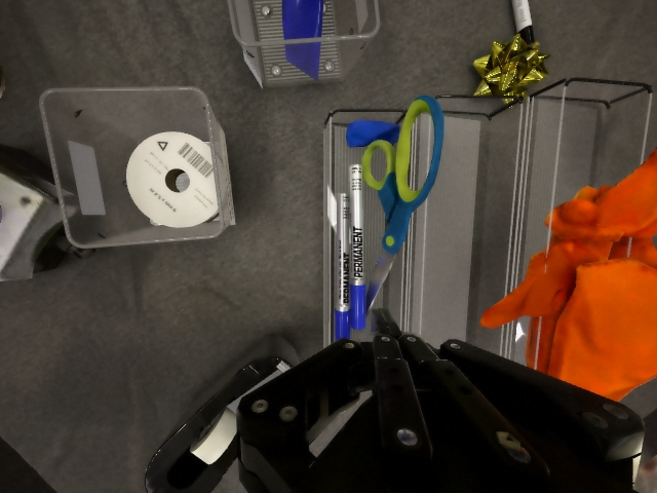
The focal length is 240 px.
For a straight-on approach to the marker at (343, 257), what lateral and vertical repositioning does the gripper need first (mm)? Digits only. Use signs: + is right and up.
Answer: -22, 30
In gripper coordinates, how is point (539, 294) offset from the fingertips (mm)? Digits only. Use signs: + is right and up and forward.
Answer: 123, 13, 23
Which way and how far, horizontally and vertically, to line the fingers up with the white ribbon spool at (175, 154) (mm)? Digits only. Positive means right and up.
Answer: -170, 123
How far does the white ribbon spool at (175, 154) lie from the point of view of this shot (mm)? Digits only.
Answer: 212
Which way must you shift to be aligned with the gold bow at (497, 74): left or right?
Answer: right
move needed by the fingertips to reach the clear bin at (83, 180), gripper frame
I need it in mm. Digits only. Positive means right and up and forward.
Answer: -209, 96, 19
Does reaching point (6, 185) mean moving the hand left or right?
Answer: left
